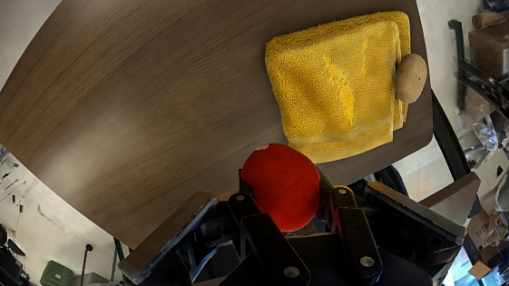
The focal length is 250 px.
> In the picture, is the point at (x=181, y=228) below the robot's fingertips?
Yes
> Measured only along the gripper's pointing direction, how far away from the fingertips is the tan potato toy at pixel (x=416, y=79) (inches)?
About 3.0 inches
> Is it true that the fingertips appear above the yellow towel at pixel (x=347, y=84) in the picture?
No
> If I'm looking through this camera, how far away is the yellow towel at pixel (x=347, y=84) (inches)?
About 10.1 inches
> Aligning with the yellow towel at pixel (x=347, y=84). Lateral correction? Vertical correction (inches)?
Right: 4.0 inches and up: 2.4 inches
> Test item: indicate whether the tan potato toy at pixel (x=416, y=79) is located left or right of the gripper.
Right
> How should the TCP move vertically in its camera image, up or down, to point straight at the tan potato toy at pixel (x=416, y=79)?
Up
